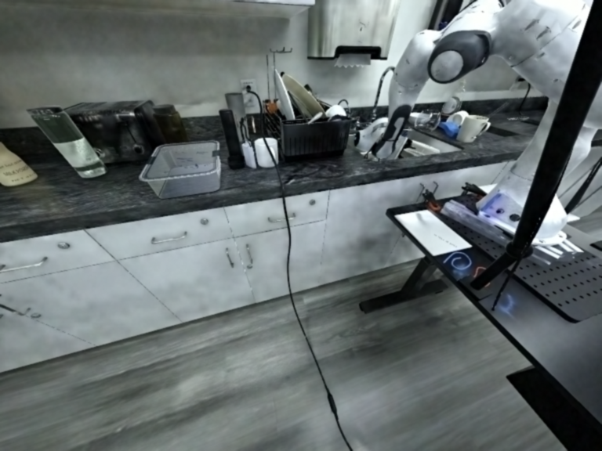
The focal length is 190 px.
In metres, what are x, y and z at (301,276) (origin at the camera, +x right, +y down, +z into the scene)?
(0.002, 0.294, 1.077)

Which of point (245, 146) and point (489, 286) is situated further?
point (245, 146)

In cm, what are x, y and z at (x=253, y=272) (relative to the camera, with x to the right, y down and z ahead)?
(-23.3, 22.9, 92.4)

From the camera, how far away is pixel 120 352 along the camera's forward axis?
102.1 cm

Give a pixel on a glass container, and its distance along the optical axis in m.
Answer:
[76, 153], 0.633 m

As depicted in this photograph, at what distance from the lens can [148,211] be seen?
1.890ft

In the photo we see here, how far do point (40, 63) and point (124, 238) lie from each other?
77.0cm

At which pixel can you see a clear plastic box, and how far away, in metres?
(192, 162), 0.610 metres

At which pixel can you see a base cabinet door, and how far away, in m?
(117, 304), 0.804 m

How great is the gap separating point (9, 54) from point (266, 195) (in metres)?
1.059

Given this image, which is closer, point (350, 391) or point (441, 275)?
point (350, 391)

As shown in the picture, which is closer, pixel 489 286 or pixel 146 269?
pixel 489 286

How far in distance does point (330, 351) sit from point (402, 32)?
1722 millimetres

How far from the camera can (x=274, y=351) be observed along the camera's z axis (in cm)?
102.6

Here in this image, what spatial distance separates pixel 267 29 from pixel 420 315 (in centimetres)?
171.1

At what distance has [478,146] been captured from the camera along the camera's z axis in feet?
3.075

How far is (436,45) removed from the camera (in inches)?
18.39

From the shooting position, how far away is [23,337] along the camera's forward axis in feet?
2.534

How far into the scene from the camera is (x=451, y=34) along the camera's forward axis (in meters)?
0.443

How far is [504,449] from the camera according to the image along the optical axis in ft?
2.545
